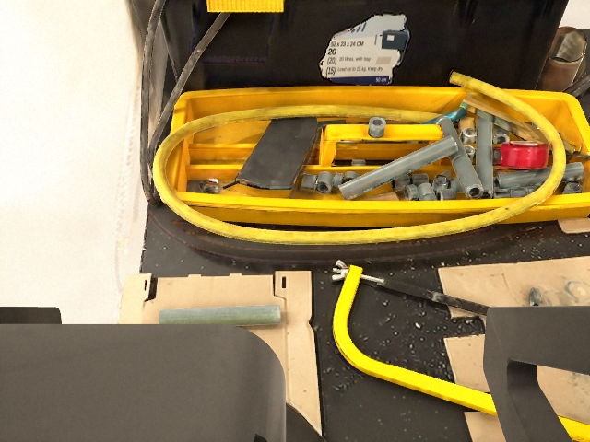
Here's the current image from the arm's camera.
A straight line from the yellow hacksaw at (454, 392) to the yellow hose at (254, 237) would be 9.5 in long.
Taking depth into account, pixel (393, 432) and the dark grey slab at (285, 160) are 13.0 in apart.
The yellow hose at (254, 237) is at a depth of 25.7 in.
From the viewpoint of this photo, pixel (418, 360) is 24.4 in away.
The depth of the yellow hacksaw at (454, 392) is 23.0 in.
